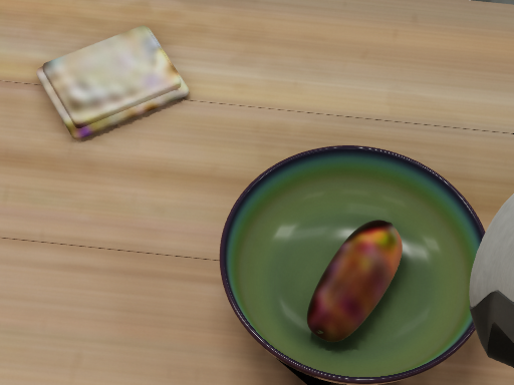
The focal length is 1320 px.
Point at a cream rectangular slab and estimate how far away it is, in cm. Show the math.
Location: (114, 85)
Opposite edges: (53, 104), (168, 57)
Apparent size = sqrt((168 - 53)**2 + (104 - 57)**2) = 124 px
True size ~ 10.5 cm
Depth = focal length * true size / apparent size = 1320 * 10.5 / 124 = 111.8 cm
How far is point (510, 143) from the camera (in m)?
1.108
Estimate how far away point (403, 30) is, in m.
1.170
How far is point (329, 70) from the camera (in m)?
1.142
